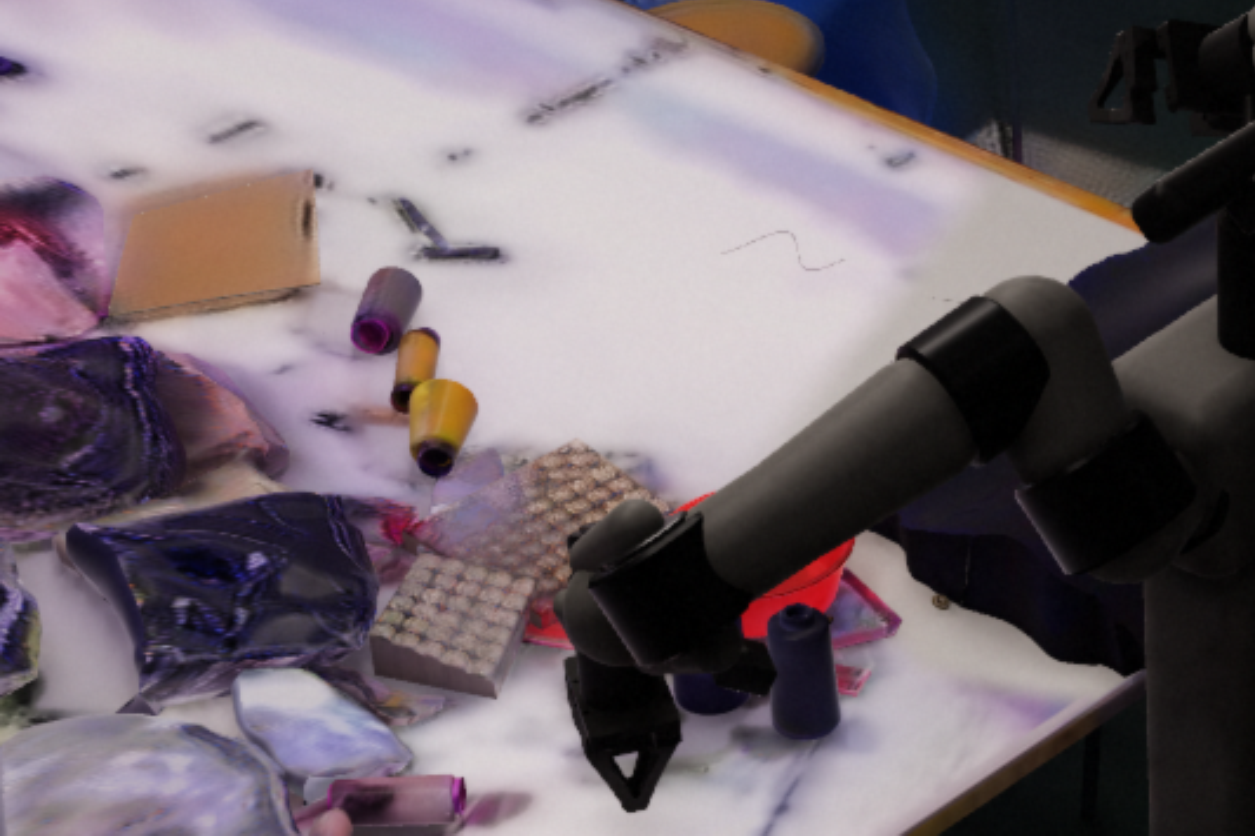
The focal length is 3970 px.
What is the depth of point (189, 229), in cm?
364.9
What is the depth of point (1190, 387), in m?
2.441
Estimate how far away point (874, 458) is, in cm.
235.2
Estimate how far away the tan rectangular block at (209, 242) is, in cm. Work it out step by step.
True span ≈ 17.9 cm
Edge pixels: (122, 256), (317, 226)
Apparent span = √((317 - 122)² + (256 - 226)²) = 197 px
Depth = focal length × true span / apparent span = 3970 × 17.9 / 197 = 360.7 cm
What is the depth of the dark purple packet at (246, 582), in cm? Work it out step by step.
True span ≈ 20.4 cm
Edge pixels: (117, 618), (366, 550)
Apparent span = √((366 - 117)² + (618 - 550)²) = 258 px
Depth = focal length × true span / apparent span = 3970 × 20.4 / 258 = 313.9 cm
